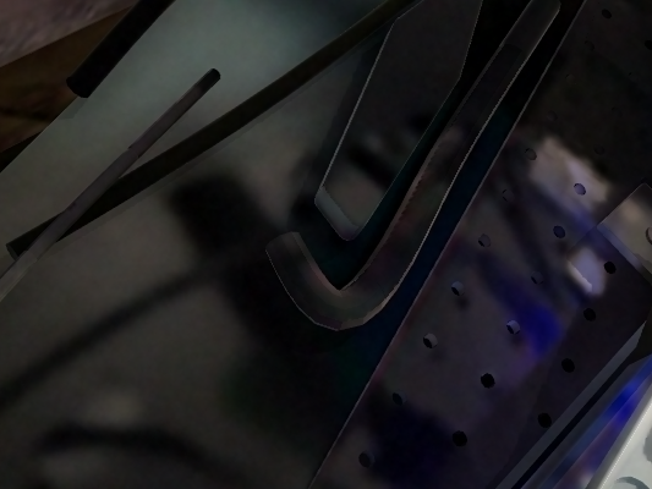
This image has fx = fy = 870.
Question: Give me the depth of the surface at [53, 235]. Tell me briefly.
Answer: Roughly 27.3 centimeters.

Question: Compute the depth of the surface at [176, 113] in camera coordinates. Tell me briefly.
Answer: I'd estimate 30.7 centimeters.

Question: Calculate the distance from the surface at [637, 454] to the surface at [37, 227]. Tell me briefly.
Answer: About 19.7 centimeters apart.

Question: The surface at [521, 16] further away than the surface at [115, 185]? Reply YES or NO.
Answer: YES

